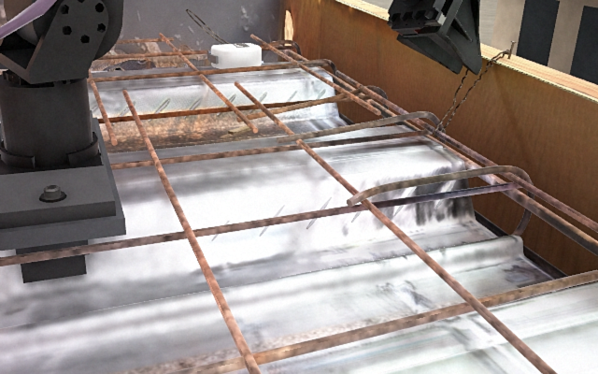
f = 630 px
What distance is the spot at (414, 16) from the camera at? Tell me briefly.
=> Close to 620 mm.
Need depth of the spot at (78, 286) from the camera. Answer in a sentence.
=> The camera is 519 mm from the spot at (78, 286).
What is the distance between the camera and the spot at (527, 115)? Tell me briefly.
=> Somewhere near 650 mm.
Give me the range from the camera to the spot at (146, 97). Tell me briefly.
=> 848 mm or so.
which one closer to camera, the spot at (133, 173) or the spot at (358, 302)? Answer in a sentence.
=> The spot at (358, 302) is nearer the lens.
Distance of the spot at (359, 164) from the lens? Tell me briefly.
=> Maybe 638 mm.
How much is the distance from the spot at (527, 115) to the spot at (146, 97)? Tell me briefly.
=> Best guess: 483 mm.
